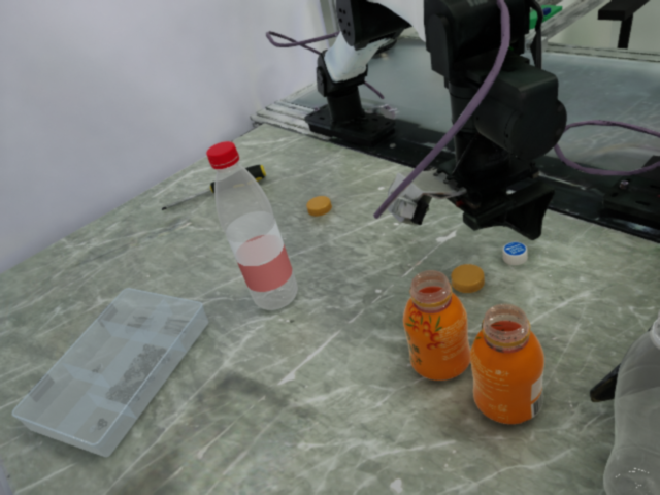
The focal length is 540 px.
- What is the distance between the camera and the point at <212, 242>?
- 865 millimetres, roughly.
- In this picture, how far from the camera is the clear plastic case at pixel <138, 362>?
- It's roughly 639 millimetres from the lens.
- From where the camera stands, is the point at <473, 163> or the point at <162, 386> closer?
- It's the point at <473, 163>.
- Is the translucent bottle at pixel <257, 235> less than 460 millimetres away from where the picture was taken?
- No
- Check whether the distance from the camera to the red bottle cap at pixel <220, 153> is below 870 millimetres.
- Yes
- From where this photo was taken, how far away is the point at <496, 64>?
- About 451 millimetres from the camera.
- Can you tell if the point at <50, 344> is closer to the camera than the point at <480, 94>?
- No
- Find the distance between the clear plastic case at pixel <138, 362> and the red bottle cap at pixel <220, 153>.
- Approximately 269 millimetres.
